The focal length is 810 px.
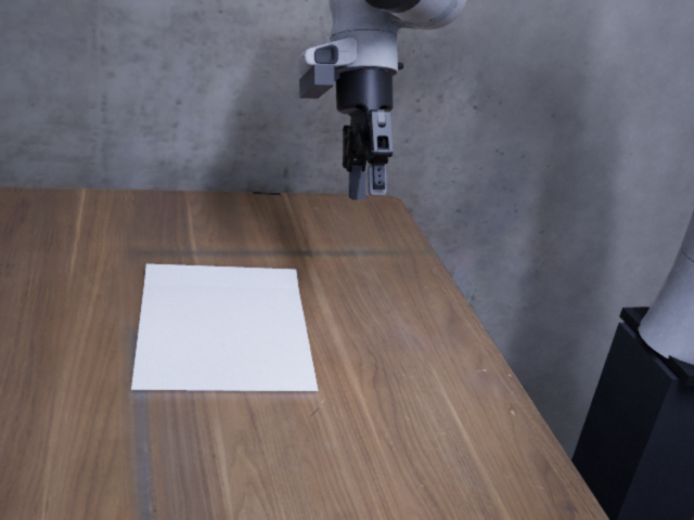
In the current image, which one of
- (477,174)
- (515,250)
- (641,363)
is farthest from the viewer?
(515,250)

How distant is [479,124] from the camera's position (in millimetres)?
1489

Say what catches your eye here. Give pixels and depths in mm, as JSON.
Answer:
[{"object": "white paper", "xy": [220, 315], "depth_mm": 1088}]

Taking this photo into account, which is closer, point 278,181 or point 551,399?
point 278,181

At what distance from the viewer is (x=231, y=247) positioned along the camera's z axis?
1.266 metres

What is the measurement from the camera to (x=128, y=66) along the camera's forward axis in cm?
131.5

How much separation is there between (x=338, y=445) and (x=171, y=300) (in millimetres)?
343

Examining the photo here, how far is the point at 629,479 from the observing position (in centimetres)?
119.8

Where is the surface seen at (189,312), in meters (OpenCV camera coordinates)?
(-0.210, 0.070, 1.085)

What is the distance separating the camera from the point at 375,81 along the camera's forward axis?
103.3cm

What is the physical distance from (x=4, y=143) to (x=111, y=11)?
28.4 centimetres

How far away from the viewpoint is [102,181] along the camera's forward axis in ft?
4.591

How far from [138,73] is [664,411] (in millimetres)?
955

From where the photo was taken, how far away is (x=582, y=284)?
1717mm

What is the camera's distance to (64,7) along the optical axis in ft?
4.110

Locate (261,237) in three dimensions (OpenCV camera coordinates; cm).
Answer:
(-13.7, -3.6, 130.7)

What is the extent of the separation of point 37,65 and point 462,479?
917 millimetres

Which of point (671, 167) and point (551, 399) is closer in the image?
point (671, 167)
